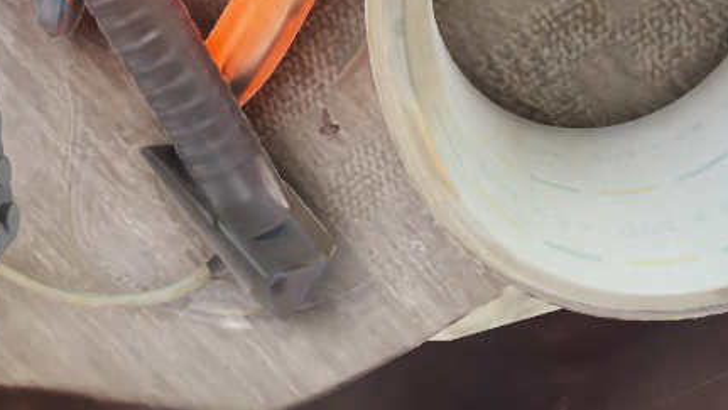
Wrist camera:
Input: Give the 3D distance separating the spot at (713,233) and the spot at (573,223). I need it in centimeters. Roughly is fine.
Output: 2
Input: Which is the more distant of the spot at (598,294) and the spot at (284,193)?
Output: spot at (284,193)
Input: Of the spot at (641,198) and the spot at (423,139), is the latter farther from the camera? True or false?
Output: false
Input: Tell me which of the spot at (713,233) and the spot at (622,134) is more distant from the lens.
Output: spot at (622,134)
Input: Find the distance between the spot at (573,223) and the camera. I need it in centimeters. Roughly is fine.
Output: 16
Input: Please give distance of the spot at (622,134) from the spot at (598,294). I need it in centimeters. Roughly is fine.
Output: 7
